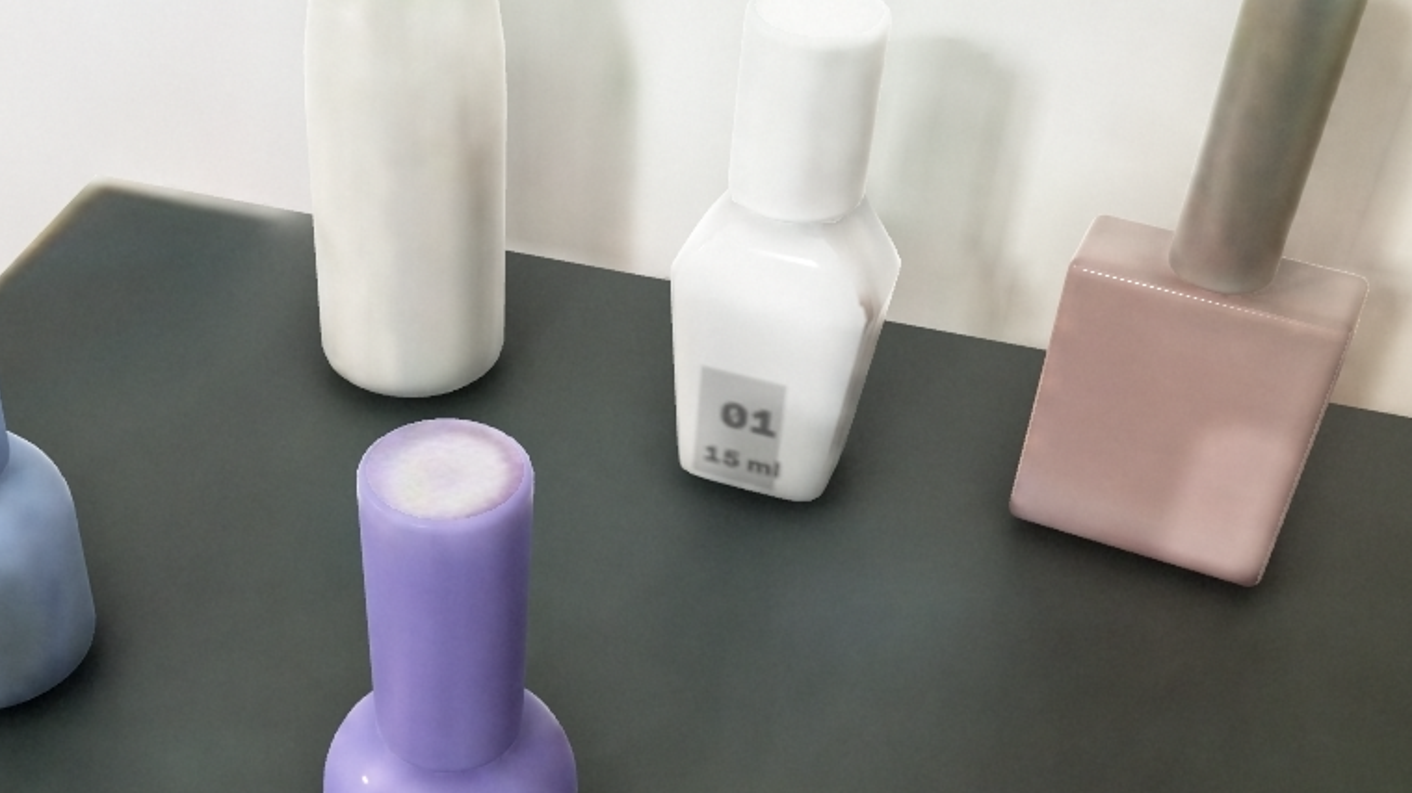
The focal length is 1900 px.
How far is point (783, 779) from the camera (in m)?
0.25
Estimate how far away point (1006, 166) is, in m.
0.31
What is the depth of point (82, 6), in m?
0.35
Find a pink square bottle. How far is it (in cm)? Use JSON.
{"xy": [1202, 485], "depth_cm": 26.8}
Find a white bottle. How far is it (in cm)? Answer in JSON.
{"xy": [418, 270], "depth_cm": 29.2}
